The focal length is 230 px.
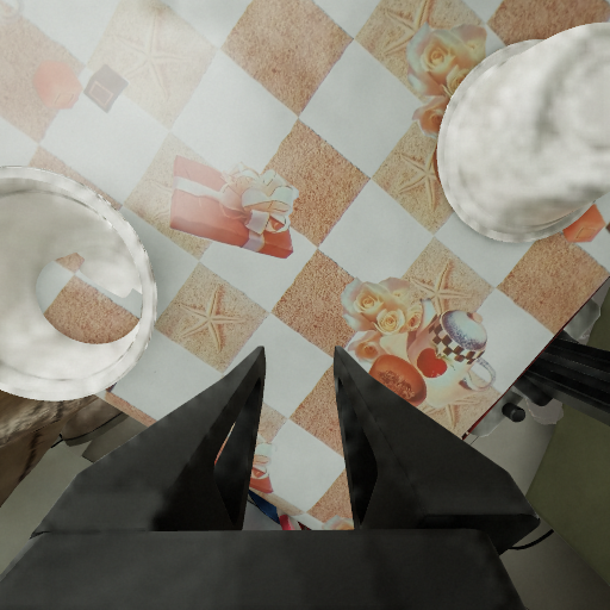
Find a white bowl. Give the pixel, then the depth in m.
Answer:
[60,217], 0.156 m

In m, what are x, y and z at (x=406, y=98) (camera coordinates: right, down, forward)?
(0.074, -0.149, 0.166)

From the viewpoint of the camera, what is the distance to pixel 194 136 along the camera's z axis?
0.544ft

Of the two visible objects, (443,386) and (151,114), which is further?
(443,386)

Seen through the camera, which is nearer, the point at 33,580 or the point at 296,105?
the point at 33,580

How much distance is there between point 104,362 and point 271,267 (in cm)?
13.3

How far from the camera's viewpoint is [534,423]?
0.823m

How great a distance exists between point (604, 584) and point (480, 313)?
1740 millimetres

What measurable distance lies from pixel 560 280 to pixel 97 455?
1.240 metres

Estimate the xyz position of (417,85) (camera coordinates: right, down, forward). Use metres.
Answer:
(0.081, -0.159, 0.165)

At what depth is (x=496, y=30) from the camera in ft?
0.528

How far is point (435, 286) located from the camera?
187 millimetres

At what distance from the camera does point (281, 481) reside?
0.201 meters

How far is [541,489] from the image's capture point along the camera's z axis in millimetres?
760

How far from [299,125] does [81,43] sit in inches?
6.13

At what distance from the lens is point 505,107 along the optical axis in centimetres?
13.5

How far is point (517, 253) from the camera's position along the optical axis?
0.183 metres
